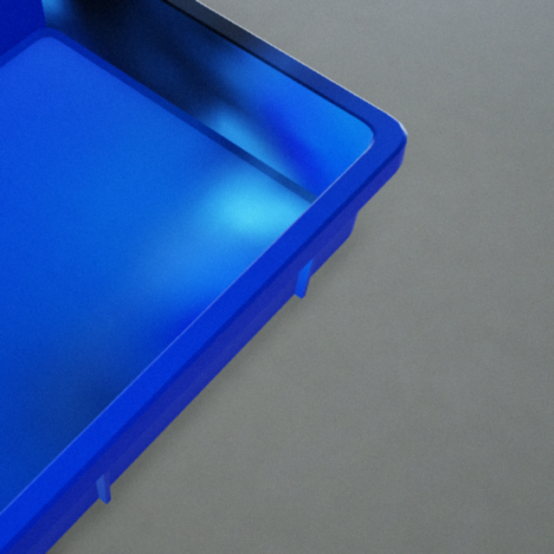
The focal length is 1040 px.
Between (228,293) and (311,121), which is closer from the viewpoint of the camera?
(228,293)

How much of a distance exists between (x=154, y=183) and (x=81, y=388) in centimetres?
10.7

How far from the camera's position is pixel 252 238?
1.500ft

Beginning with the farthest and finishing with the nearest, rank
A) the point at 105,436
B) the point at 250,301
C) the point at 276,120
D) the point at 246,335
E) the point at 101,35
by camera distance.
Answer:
1. the point at 101,35
2. the point at 276,120
3. the point at 246,335
4. the point at 250,301
5. the point at 105,436

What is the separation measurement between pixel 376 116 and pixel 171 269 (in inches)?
4.31

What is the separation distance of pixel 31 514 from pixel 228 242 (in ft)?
0.558

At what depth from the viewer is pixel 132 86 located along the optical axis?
0.505 metres

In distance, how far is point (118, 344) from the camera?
0.425 metres

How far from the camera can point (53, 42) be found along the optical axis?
52.1 cm

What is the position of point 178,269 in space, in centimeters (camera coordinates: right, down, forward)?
(-4.2, -0.3, 44.7)

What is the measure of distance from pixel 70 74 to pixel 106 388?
0.175 metres

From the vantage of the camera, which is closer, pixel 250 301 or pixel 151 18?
pixel 250 301

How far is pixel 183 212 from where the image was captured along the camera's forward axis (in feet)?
1.523

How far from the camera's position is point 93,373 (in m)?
0.418

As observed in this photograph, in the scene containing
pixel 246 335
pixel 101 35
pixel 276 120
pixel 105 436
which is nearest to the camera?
pixel 105 436

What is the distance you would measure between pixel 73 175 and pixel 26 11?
3.77 inches

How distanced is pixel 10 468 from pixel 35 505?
0.248 feet

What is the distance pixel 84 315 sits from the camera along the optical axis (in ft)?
1.420

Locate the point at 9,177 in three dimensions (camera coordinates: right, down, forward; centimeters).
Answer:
(-12.2, -4.5, 47.2)

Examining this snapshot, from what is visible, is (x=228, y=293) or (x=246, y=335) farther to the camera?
(x=246, y=335)

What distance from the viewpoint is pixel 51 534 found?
0.369m

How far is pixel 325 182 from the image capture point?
0.457 m

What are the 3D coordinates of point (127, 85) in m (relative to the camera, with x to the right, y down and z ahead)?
(-0.073, -0.094, 0.506)
